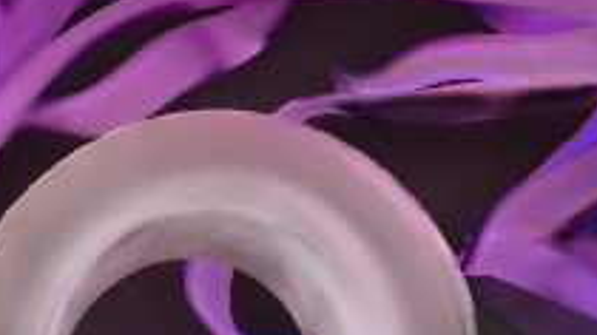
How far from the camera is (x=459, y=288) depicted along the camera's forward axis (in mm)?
96

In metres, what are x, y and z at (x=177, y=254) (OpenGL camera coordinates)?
(-0.013, -0.009, -0.115)

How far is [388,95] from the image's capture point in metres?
0.15

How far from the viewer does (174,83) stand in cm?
16.3

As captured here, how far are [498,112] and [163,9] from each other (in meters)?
0.05

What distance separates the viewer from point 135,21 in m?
0.16

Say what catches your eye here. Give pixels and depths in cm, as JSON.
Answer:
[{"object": "tape roll", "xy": [316, 262], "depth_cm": 9.9}]

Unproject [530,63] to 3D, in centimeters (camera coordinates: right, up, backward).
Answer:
(3.3, 1.5, -15.3)

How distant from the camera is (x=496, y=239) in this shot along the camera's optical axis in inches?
6.11

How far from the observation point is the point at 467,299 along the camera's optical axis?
0.314ft

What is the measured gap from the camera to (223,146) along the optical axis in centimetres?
10.1

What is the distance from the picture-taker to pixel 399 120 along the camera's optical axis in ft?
0.48
